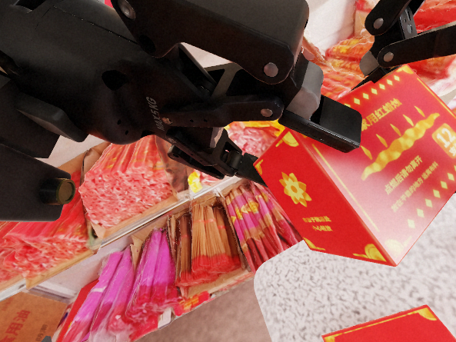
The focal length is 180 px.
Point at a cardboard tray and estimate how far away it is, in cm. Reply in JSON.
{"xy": [97, 244], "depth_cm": 57.8}
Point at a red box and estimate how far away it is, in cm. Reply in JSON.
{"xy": [416, 184], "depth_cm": 9.4}
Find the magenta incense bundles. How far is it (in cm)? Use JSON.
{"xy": [115, 326], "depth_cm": 74.5}
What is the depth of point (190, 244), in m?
0.872
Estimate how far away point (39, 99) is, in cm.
8.8
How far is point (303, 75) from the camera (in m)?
0.066
